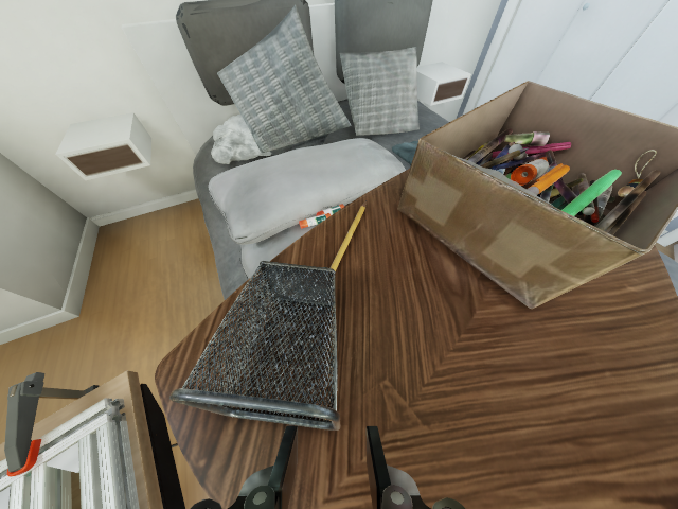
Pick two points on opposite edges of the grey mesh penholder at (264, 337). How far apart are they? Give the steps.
Physical size ≈ 13.6 cm
Edges: (254, 419), (275, 262)
Apparent size = √((275 - 254)² + (419 - 262)²) = 158 px
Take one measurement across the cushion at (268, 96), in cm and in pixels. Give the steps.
Physical size ≈ 42.6 cm
Edges: (240, 112), (319, 68)
Apparent size = √((319 - 240)² + (112 - 68)²) = 90 px
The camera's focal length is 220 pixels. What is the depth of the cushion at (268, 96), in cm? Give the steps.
Depth = focal length · physical size / apparent size = 220 · 42.6 / 90 = 104.1 cm
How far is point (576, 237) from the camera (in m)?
0.173
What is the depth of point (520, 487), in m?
0.165
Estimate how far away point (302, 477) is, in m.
0.170
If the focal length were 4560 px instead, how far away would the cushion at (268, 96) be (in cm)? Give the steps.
Depth = focal length · physical size / apparent size = 4560 · 42.6 / 90 = 2158.4 cm
